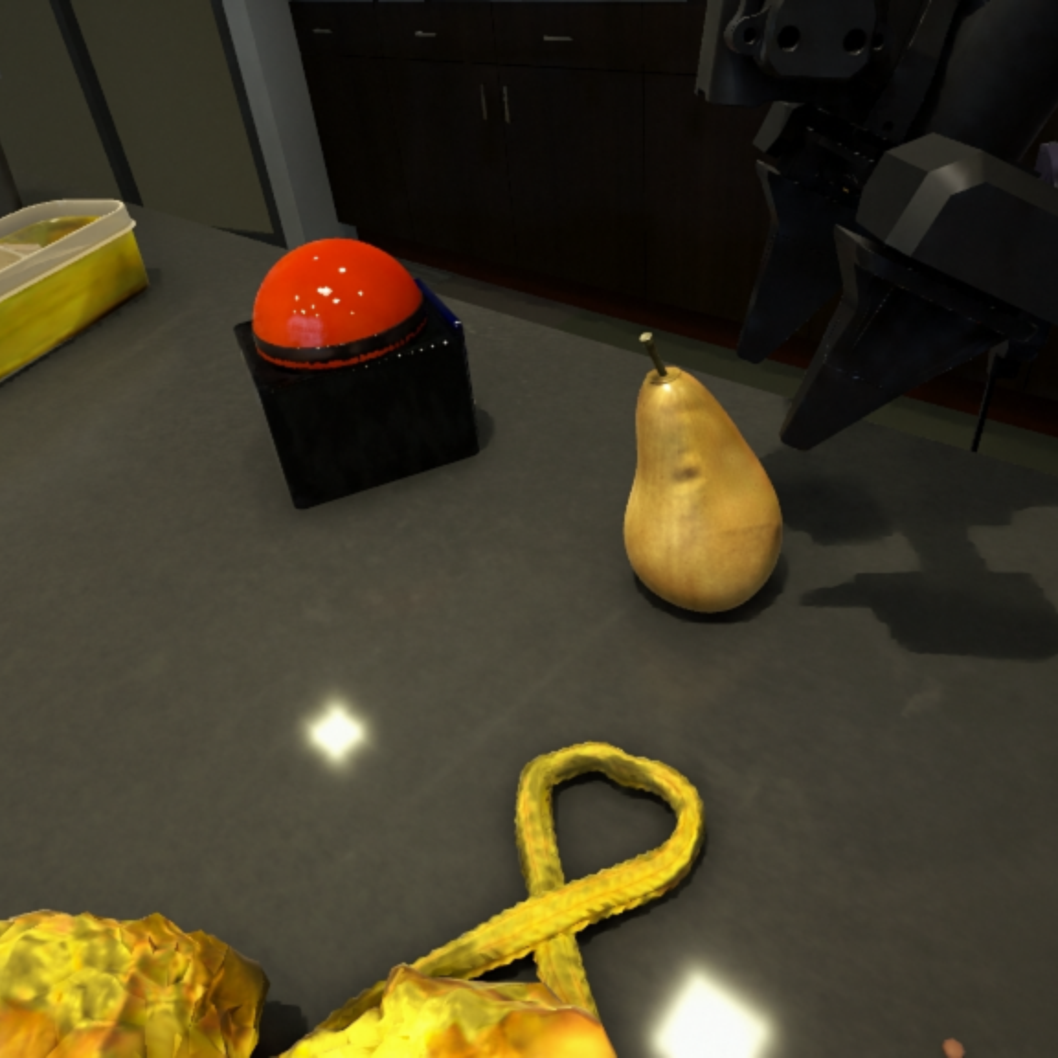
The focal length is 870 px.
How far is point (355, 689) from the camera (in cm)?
35.6
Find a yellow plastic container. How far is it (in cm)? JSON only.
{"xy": [57, 305], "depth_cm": 66.2}
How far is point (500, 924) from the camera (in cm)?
25.5
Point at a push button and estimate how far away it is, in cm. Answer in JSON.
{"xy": [408, 403], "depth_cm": 45.1}
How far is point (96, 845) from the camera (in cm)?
31.0
